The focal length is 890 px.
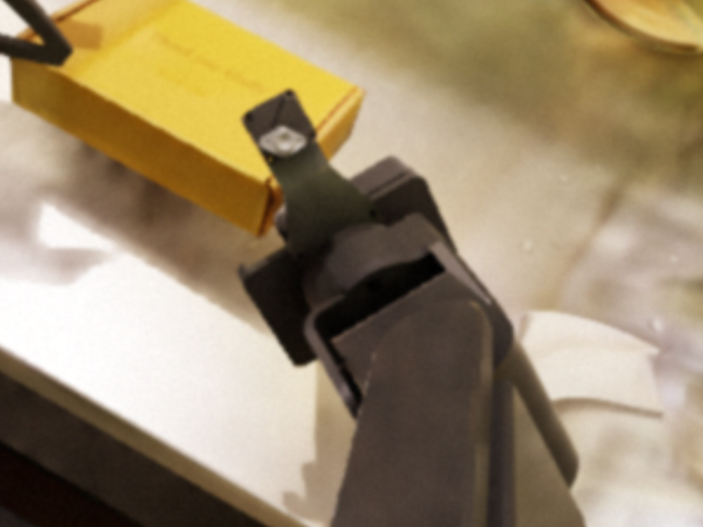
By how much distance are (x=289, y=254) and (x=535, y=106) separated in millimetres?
369

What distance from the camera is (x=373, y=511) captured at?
239 mm

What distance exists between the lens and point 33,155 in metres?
0.609

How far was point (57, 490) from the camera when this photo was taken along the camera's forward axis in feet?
3.997

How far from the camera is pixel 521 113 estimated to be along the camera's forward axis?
71.7 cm

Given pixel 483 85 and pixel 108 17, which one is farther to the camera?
pixel 483 85

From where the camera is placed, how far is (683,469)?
58.5 centimetres

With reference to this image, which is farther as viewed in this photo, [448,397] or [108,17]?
[108,17]

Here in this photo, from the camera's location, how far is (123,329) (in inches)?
21.99

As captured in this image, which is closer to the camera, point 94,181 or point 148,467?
point 94,181

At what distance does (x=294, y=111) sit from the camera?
383 mm

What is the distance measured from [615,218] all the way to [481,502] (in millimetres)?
488

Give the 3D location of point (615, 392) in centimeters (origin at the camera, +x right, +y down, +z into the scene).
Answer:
(17.4, 8.5, 59.4)

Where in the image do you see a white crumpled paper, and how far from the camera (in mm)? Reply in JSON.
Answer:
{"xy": [610, 357], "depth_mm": 607}

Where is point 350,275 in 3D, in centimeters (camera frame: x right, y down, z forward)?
(-0.1, 0.5, 38.6)

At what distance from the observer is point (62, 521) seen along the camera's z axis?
120.0cm

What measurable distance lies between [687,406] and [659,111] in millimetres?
266

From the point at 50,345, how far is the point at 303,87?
0.224 m
